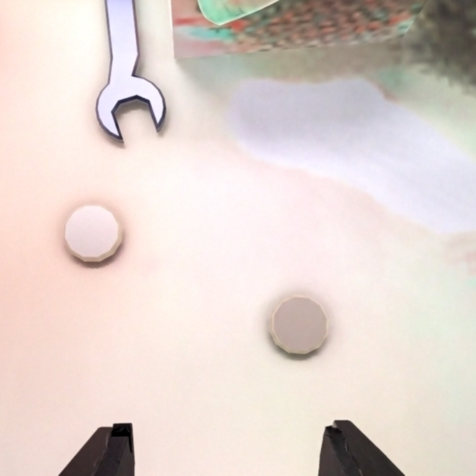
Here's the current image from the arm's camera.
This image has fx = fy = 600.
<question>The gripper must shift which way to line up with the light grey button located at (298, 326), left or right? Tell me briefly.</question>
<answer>Looks like right.</answer>
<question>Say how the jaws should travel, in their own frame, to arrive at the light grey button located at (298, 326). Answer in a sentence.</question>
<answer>Move the gripper 21 millimetres to the right, 22 millimetres down and 64 millimetres forward.</answer>
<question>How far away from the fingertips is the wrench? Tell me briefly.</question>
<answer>Roughly 122 millimetres.</answer>
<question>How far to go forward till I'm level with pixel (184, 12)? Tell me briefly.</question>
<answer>Around 98 millimetres to go.</answer>
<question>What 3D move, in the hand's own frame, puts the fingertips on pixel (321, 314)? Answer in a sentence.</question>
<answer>You'd move 27 millimetres to the right, 19 millimetres down and 67 millimetres forward.</answer>
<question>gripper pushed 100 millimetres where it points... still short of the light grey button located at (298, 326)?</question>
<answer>No</answer>
